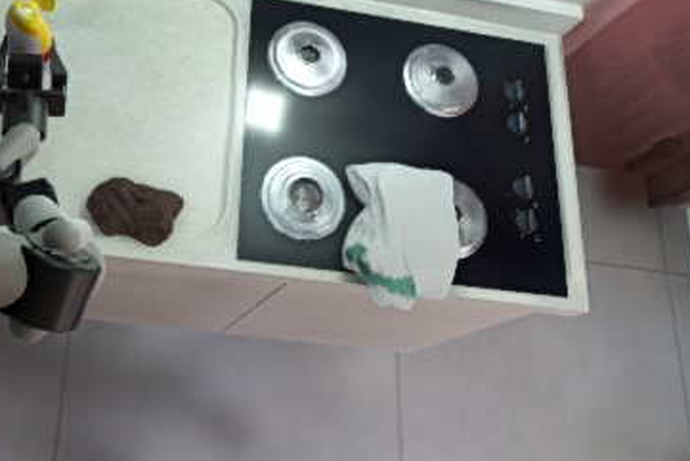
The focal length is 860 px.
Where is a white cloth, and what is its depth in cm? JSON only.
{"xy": [394, 241], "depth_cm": 133.7}
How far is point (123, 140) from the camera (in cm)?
135.0
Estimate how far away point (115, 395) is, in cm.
198.2
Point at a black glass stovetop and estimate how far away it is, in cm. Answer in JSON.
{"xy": [492, 85], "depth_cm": 153.3}
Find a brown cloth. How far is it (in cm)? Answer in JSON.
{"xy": [113, 205], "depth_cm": 128.4}
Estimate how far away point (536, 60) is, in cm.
157.5
